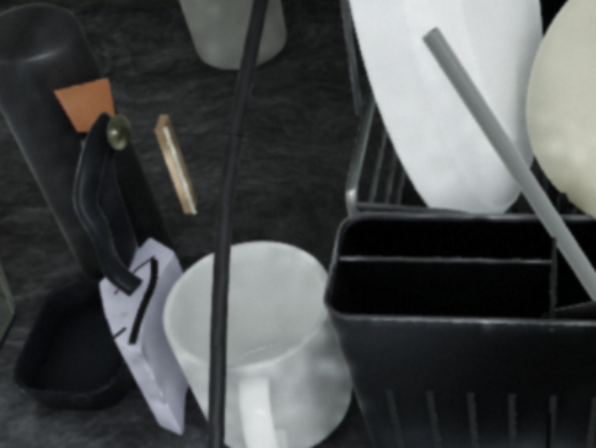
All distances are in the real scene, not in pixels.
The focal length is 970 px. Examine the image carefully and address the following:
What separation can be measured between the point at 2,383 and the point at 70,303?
2.50 inches

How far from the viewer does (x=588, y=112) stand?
0.41 m

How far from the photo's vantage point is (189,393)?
1.904ft

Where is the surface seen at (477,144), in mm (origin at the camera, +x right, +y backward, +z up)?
(79, -427, 35)

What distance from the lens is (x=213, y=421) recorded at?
0.46 metres

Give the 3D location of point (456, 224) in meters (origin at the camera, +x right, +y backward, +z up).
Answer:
(0.069, -0.423, 0.000)

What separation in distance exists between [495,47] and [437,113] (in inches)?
2.71

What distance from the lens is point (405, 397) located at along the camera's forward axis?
17.00 inches

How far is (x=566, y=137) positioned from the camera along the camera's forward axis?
0.41 m

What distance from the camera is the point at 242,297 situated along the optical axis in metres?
0.56

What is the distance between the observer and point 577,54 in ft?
1.43

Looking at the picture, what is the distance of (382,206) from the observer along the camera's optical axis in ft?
1.43

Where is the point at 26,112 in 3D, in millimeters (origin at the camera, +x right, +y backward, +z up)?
(-141, -549, 57)

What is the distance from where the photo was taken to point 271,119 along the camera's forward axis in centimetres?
75.2

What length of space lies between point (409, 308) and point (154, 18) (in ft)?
1.70
